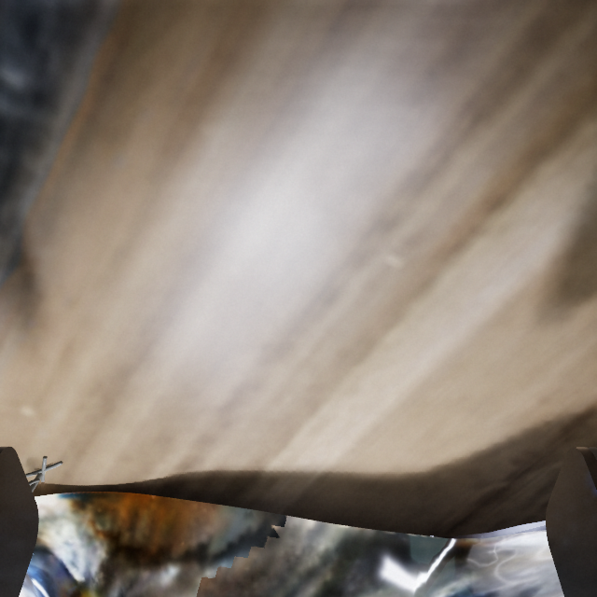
(1) Are the camera and the point at column 94, row 262 separated by more than 7cm?
(A) No
(B) Yes
Solution: (B) Yes
(2) Quick one: the point at column 352, row 509 or the point at column 244, row 62, which is farther out from the camera?
(A) the point at column 244, row 62
(B) the point at column 352, row 509
Solution: (B) the point at column 352, row 509
(3) What is the depth value of the point at column 125, row 425?
(A) 90.9cm
(B) 48.8cm
(C) 26.2cm
(D) 14.1cm
Solution: (D) 14.1cm
(4) Can you tell me whether the point at column 234, row 504 or the point at column 398, row 185 is closer to the camera?
(A) the point at column 234, row 504
(B) the point at column 398, row 185
Solution: (B) the point at column 398, row 185
(5) What is the distance between the camera and the point at column 420, row 575?
(A) 14.8cm
(B) 9.2cm
Solution: (A) 14.8cm
